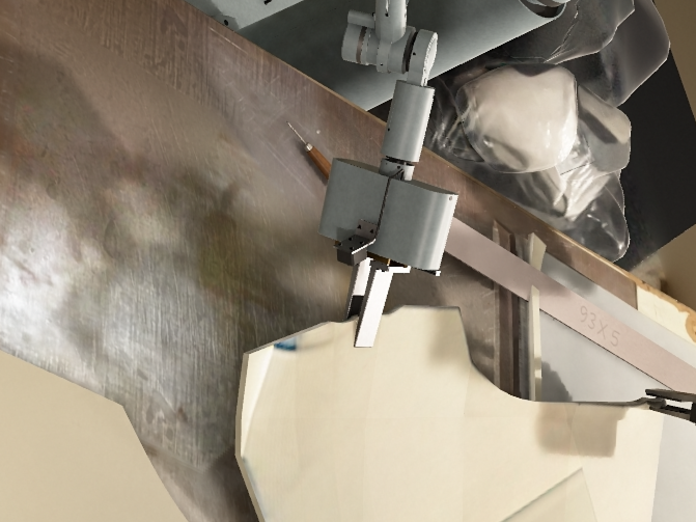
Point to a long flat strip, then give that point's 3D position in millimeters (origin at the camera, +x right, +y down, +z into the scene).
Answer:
(488, 264), at (171, 4, 3286)

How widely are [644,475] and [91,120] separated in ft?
2.996

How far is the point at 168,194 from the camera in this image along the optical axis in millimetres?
2896

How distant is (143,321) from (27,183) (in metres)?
0.193

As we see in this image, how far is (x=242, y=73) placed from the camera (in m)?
3.074

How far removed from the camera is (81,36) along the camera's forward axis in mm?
2870

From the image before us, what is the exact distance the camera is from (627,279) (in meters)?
3.596

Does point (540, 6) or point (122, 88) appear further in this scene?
point (540, 6)

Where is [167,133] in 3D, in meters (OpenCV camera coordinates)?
(-0.196, -0.139, 2.930)

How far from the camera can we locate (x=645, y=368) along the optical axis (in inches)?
138.32

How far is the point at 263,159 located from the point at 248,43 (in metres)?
0.147

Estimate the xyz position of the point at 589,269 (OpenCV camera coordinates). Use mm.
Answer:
(317, 11, 3529)

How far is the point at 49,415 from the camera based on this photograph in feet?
8.598

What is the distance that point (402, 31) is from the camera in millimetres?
2816

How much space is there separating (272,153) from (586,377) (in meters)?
0.577

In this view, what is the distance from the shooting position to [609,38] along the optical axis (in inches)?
179.16

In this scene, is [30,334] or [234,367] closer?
[30,334]

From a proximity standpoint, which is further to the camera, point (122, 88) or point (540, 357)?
point (540, 357)
